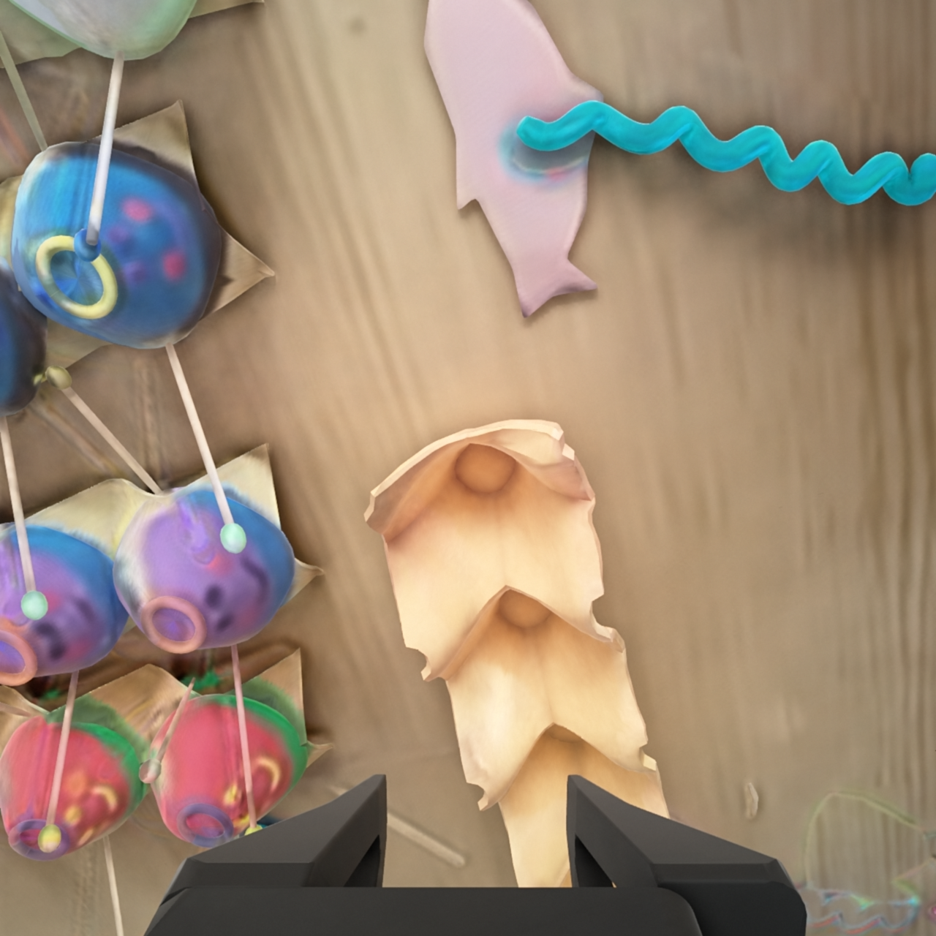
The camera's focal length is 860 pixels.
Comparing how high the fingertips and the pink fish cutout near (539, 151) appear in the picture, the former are lower.
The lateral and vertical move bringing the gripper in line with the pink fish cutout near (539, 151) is 0.6 inches to the right and 5.6 inches up.
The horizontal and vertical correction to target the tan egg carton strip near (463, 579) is 0.1 inches to the left and 1.5 inches up.
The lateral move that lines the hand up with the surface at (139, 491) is 3.5 inches to the left.
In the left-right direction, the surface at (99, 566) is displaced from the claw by 3.9 inches to the left.
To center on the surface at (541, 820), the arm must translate right.
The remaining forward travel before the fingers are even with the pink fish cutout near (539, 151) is 1.2 inches.
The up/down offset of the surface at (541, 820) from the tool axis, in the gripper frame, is 1.8 inches down.
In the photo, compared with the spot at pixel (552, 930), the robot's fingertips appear higher.
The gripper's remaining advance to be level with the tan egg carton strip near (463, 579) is 1.5 inches.
